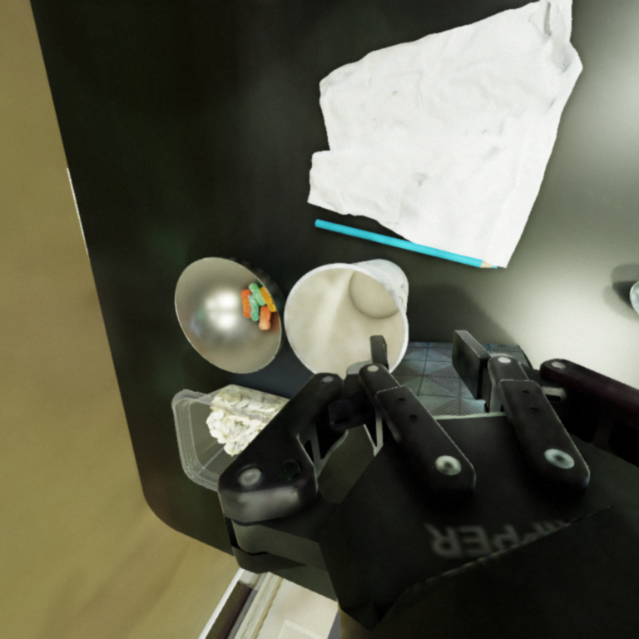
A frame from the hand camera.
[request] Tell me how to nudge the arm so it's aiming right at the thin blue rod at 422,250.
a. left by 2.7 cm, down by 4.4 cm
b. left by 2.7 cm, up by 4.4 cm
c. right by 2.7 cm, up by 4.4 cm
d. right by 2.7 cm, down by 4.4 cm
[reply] c
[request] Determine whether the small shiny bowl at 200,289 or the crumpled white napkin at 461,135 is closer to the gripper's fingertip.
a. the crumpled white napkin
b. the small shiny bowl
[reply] a
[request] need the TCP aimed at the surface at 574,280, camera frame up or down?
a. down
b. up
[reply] b
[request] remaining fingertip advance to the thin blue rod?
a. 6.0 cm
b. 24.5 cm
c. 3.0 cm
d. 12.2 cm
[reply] d
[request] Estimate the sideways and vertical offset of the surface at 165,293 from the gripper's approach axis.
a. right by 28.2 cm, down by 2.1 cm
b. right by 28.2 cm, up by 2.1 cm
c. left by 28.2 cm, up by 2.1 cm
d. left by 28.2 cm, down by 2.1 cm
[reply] d
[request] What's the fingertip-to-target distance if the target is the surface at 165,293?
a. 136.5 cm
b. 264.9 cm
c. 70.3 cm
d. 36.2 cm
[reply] d
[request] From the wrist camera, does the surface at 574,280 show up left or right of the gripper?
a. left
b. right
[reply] b
